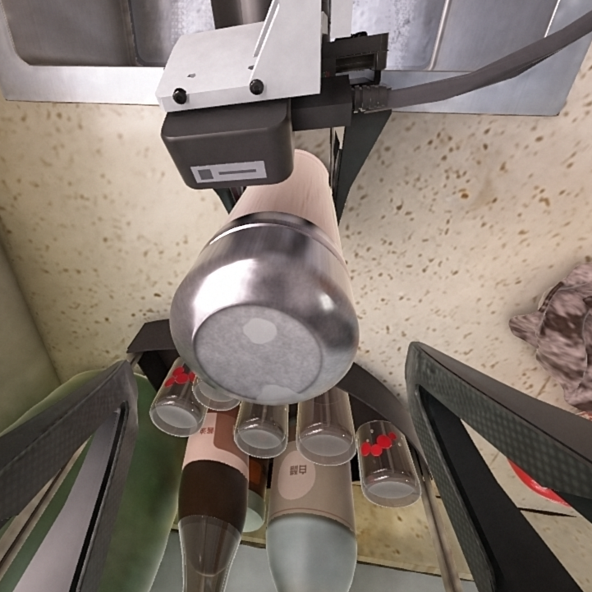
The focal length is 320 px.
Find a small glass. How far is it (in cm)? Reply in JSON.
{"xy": [383, 463], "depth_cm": 32.0}
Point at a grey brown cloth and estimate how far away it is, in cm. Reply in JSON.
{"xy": [589, 345], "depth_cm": 27.3}
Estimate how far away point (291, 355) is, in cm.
9.5
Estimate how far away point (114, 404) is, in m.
0.086
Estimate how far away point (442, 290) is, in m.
0.286
